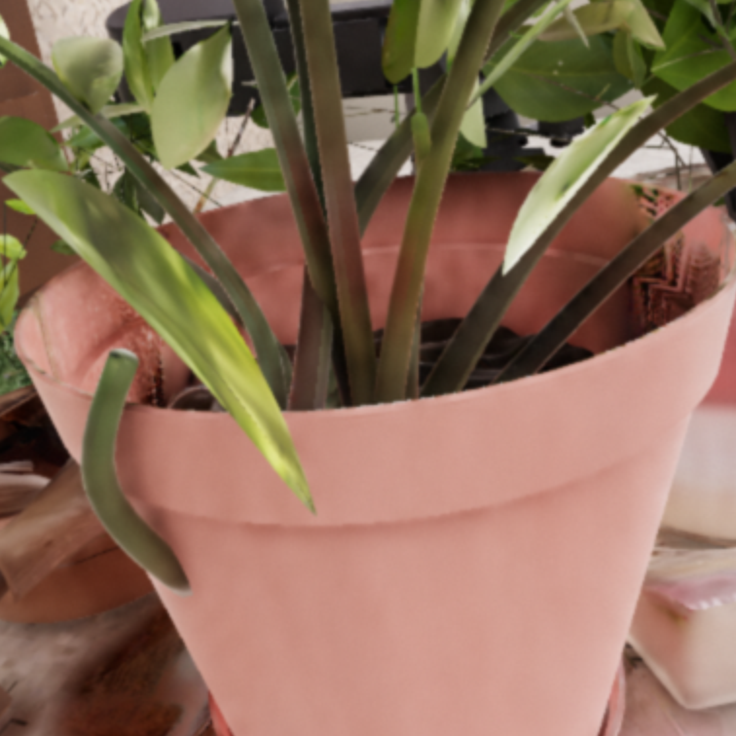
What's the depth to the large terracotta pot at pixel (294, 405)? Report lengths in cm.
27.0

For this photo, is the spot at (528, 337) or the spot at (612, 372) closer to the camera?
spot at (612, 372)

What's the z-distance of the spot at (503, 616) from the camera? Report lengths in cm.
25.8

